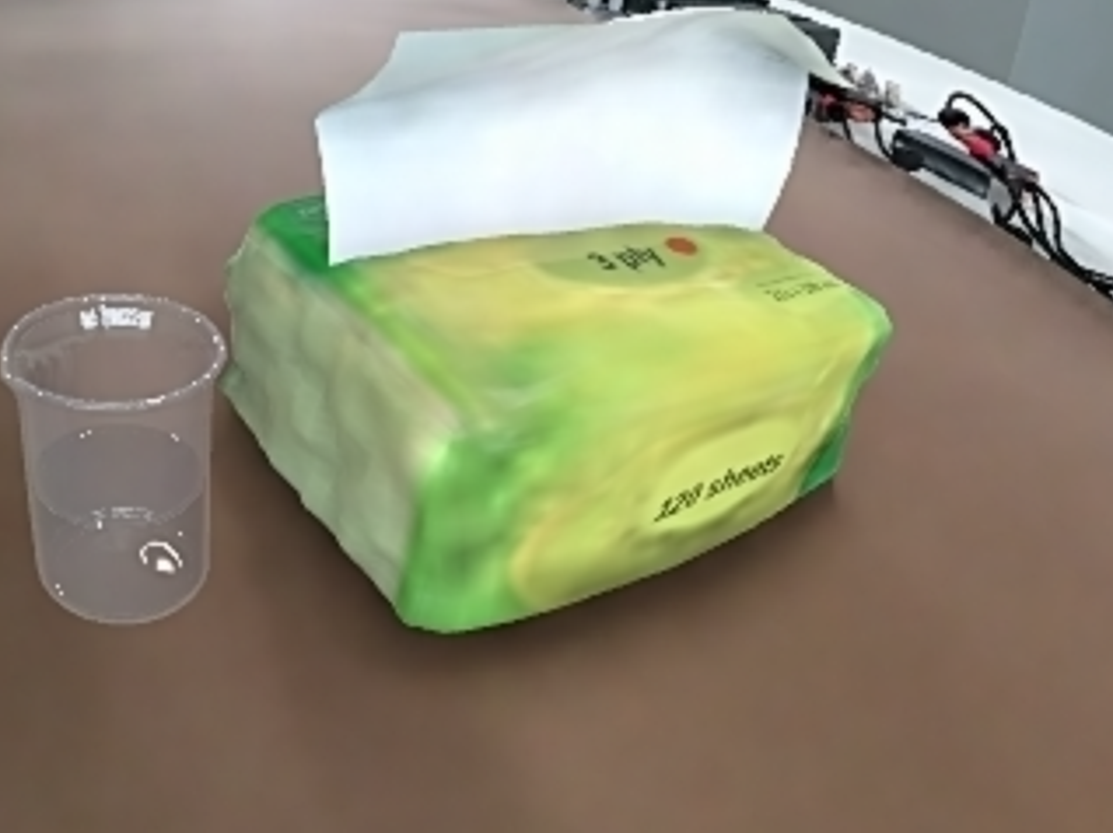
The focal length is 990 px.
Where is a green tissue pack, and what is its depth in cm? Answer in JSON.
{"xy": [432, 421], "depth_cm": 15.7}
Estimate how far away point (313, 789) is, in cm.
14.1
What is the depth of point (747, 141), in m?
0.23
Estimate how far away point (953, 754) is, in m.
0.16
